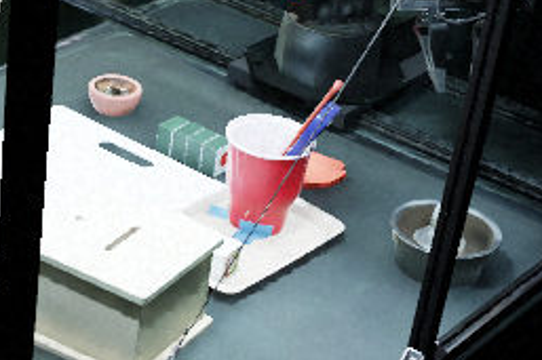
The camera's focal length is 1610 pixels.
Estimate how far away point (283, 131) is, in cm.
179.8
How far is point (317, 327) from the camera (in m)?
1.66
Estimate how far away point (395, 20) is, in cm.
212.8
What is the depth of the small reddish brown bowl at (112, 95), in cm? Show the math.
Real size: about 6.5 cm
Opposite edges: (89, 94), (140, 94)
Apparent size = 140 - 89 = 51 px
Depth = focal length * real size / apparent size = 1610 * 6.5 / 51 = 205.2 cm
